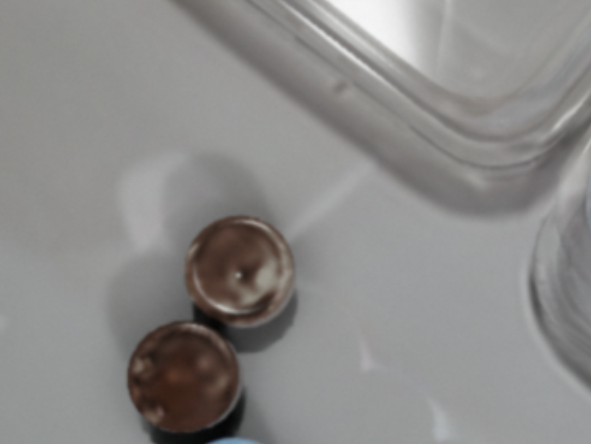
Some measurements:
1. Edge to edge, how wide is the brown disc at (x=187, y=382) (metres)? Number only.
0.020
